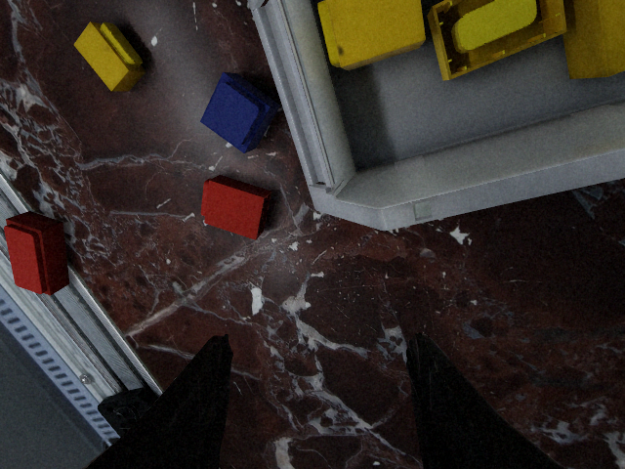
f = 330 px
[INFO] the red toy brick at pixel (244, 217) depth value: 0.218 m
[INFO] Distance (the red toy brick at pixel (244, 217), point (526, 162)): 0.158 m
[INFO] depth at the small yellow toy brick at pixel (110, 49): 0.191 m
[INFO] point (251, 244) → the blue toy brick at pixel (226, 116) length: 0.095 m
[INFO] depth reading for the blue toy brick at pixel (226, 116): 0.185 m
